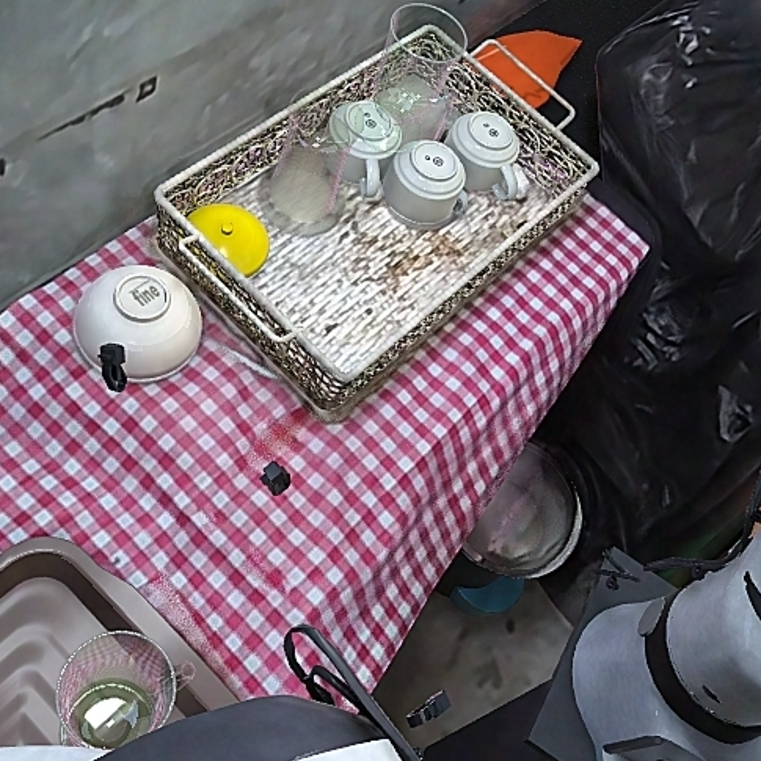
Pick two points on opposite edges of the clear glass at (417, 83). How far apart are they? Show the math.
Actual size: about 15.2 cm
Edges: (394, 154), (442, 9)
Size in pixels = sqrt((442 - 394)^2 + (154 - 9)^2) = 153 px
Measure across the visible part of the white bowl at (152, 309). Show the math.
Actual size: about 11.0 cm
Edges: (78, 301), (199, 341)
Size in pixels = sqrt((199 - 78)^2 + (341 - 301)^2) = 127 px
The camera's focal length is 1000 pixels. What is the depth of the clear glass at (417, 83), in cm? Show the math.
Distance from the camera = focal length * actual size / size in pixels = 1000 * 15.2 / 153 = 99.3 cm
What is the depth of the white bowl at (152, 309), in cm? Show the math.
Distance from the camera = focal length * actual size / size in pixels = 1000 * 11.0 / 127 = 86.6 cm
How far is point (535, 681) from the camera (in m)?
1.592
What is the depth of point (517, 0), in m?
1.399
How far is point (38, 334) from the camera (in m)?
0.878
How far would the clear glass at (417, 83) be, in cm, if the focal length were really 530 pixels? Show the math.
Distance from the camera = focal length * actual size / size in pixels = 530 * 15.2 / 153 = 52.7 cm
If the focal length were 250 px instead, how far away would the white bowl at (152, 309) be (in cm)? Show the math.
Distance from the camera = focal length * actual size / size in pixels = 250 * 11.0 / 127 = 21.7 cm
